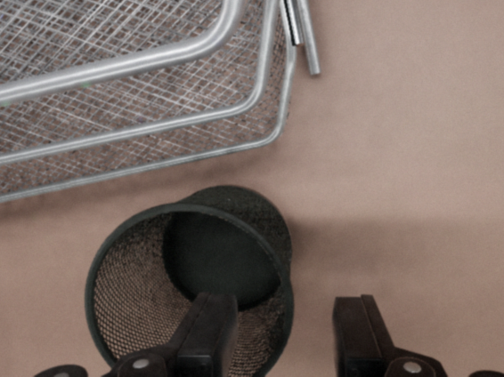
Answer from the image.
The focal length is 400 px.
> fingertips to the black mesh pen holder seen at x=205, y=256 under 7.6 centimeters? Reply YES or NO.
NO
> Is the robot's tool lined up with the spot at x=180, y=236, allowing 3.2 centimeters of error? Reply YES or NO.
NO
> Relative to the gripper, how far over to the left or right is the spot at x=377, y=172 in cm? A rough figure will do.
5 centimeters to the right
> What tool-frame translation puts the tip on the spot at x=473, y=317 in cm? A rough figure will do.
12 centimeters to the right; 5 centimeters down; 10 centimeters forward
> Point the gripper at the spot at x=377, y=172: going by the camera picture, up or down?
Up
